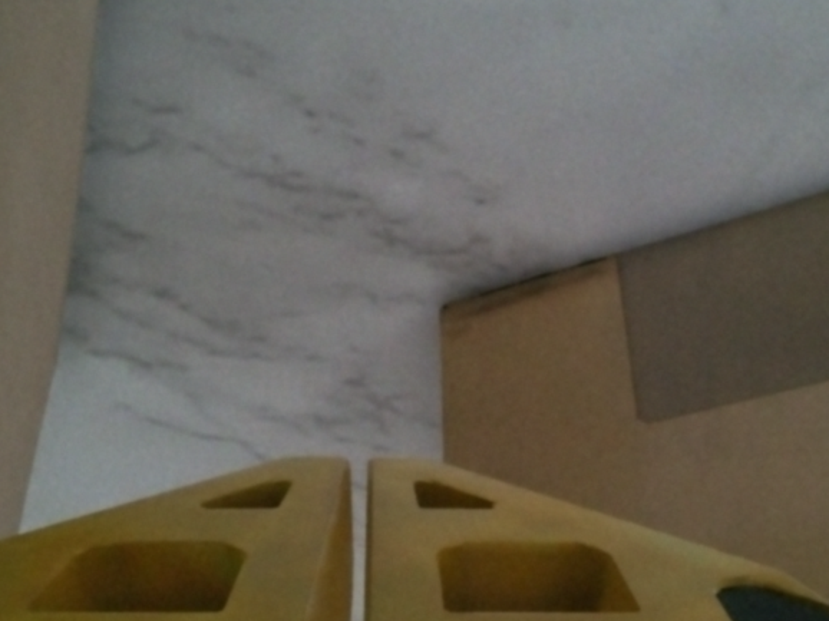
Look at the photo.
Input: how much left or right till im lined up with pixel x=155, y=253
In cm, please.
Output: 5.1 cm left
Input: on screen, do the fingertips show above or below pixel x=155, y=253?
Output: below
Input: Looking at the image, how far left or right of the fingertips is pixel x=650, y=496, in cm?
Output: 5.0 cm right
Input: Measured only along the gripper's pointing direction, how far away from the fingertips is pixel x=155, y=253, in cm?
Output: 15.4 cm
